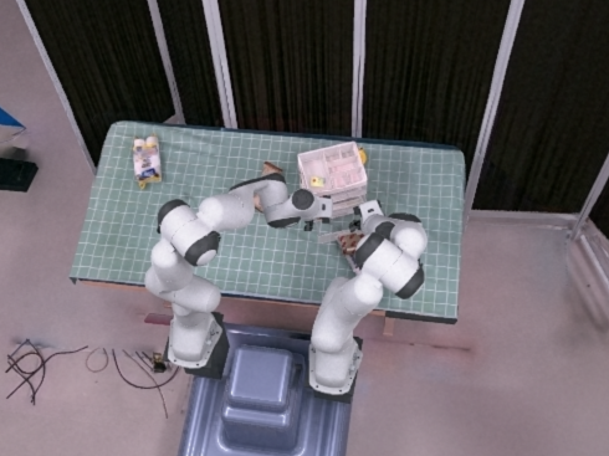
Input: How do the spot at x=344, y=132 and the spot at x=573, y=5 compare, which is closer to the camera?
Output: The spot at x=573, y=5
Input: What's the range from the camera to the spot at x=246, y=455? Use m.
Output: 3.35 m
Input: In this picture, how far from the camera is the spot at x=466, y=63? Use m.
Output: 3.20 m
Input: What's the camera depth reading for the spot at x=513, y=39? Use m.
Output: 2.98 m
